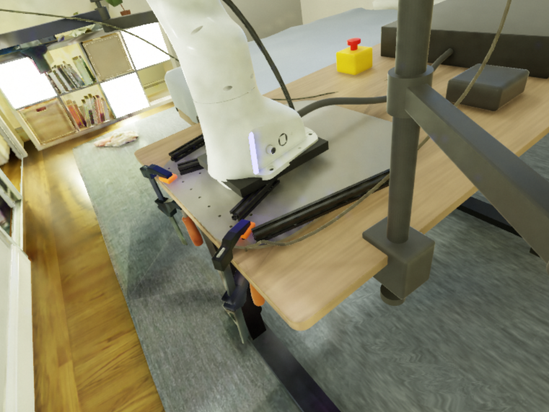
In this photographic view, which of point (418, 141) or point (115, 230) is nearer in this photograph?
point (418, 141)

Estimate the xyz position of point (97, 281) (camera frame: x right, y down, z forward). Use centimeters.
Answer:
(-84.6, 36.1, 160.1)

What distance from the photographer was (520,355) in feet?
3.38

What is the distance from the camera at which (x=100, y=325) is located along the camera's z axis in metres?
1.40

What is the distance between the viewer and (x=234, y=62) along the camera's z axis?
19.54 inches

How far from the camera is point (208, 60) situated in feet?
1.59

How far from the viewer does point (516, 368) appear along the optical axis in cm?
100.4

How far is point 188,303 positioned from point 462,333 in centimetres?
102.1

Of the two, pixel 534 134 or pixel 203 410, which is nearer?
pixel 534 134

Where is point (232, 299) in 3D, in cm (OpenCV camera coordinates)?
(-6.6, 14.7, 53.1)

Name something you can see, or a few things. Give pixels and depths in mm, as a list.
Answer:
- emergency stop box (348,56): 990 mm

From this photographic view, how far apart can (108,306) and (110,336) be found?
166mm

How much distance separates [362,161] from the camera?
0.64 metres

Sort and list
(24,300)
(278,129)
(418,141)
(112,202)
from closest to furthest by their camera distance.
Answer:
(418,141) < (278,129) < (24,300) < (112,202)

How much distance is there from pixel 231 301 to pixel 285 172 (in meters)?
0.24

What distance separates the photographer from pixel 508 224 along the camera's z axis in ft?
4.35

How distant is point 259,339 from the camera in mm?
1133

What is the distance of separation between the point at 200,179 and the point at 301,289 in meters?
0.35
